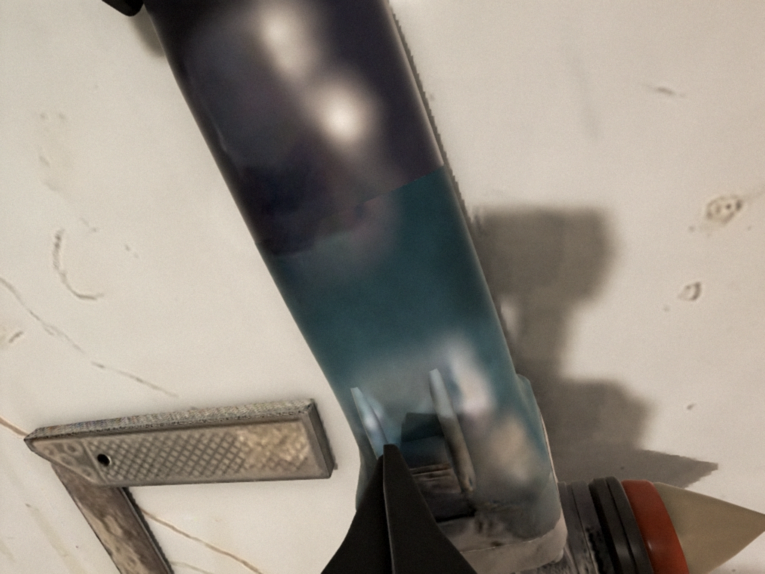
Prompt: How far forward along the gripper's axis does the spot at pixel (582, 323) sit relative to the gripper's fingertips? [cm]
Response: 7.4

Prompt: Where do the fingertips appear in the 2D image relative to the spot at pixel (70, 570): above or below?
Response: Above

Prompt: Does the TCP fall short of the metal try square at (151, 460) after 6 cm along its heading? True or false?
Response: True

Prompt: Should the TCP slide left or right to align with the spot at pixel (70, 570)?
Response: left

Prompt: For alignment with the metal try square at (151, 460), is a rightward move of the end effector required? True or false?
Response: False

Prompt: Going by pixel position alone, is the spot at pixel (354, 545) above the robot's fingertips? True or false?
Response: False

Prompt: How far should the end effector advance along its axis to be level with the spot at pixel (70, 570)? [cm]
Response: 11.8

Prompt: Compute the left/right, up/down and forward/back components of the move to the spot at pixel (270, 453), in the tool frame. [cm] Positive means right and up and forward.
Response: -5.7, -7.6, 8.4

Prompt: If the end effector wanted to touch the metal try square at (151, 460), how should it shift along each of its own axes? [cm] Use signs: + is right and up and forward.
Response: -12.4, -9.1, 9.5

